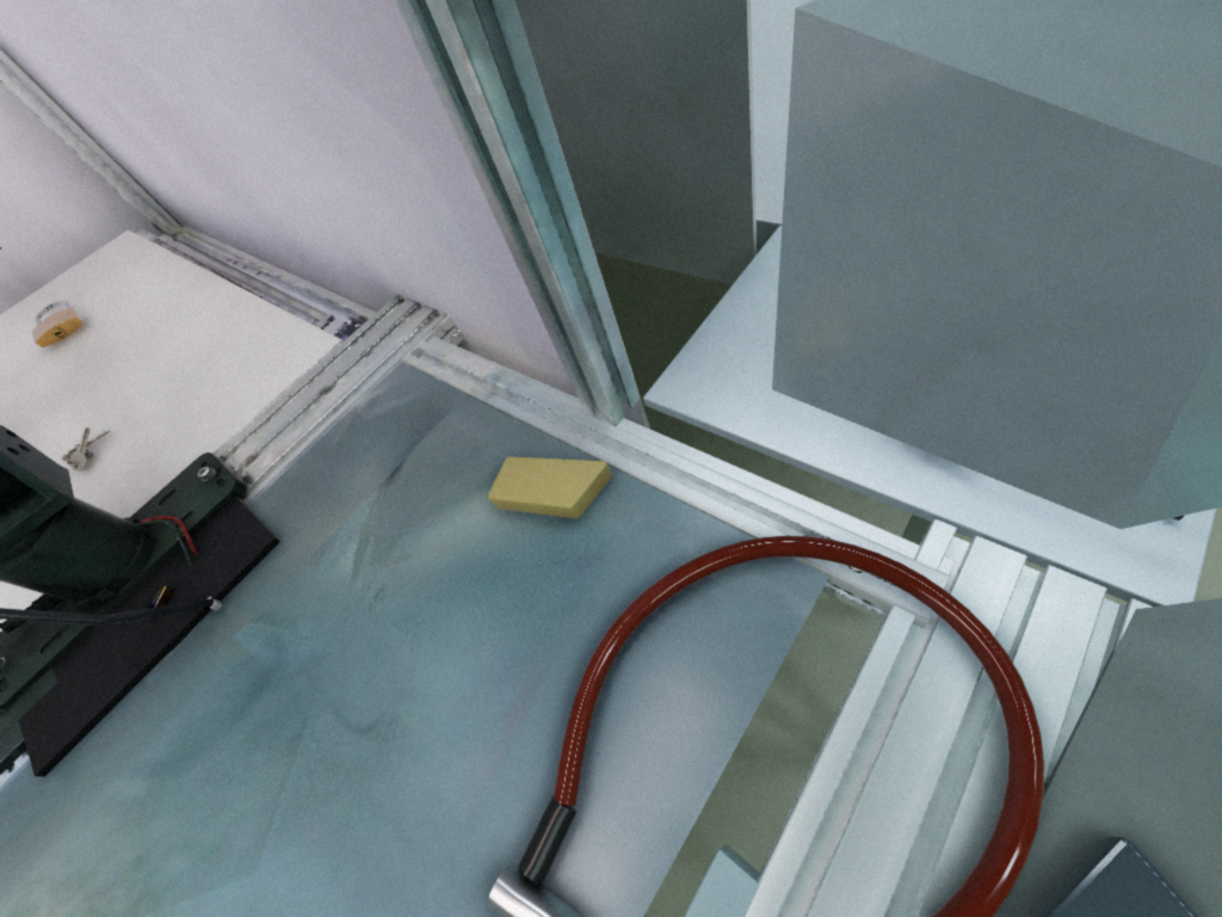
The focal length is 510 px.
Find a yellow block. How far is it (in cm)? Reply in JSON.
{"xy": [562, 497], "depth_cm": 30.8}
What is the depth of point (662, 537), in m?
0.29
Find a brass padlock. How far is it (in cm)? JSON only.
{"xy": [62, 328], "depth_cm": 66.5}
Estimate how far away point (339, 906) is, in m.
0.23
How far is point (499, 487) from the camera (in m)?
0.32
